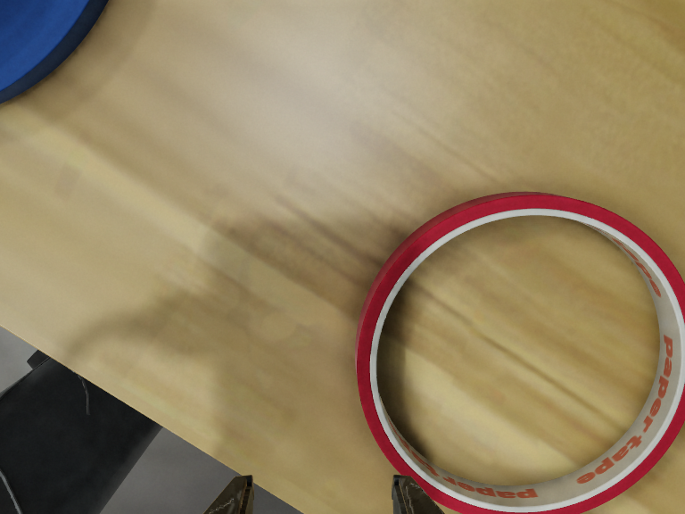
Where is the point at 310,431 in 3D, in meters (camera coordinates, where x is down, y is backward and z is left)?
(0.048, -0.189, 0.009)

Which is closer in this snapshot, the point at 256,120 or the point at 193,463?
the point at 256,120

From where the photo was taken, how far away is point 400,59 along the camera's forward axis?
0.570 feet

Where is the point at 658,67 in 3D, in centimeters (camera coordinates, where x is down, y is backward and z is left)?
(-4.7, -17.6, -7.9)

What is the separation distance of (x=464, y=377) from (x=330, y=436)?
0.040 m

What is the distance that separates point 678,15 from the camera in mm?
174

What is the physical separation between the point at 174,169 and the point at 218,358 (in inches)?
2.02

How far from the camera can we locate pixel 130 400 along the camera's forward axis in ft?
0.612

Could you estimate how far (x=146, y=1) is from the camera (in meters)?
0.170

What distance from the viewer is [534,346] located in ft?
0.614

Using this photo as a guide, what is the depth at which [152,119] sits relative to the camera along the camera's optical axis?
6.86 inches

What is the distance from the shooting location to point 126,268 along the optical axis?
180 millimetres

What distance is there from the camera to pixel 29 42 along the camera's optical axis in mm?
159

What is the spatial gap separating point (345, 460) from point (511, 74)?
0.111 m

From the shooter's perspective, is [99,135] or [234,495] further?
[99,135]

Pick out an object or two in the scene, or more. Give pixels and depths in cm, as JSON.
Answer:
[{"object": "red tape roll", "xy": [665, 426], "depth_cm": 17.9}]

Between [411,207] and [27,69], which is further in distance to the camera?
[411,207]

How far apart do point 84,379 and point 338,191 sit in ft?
0.666
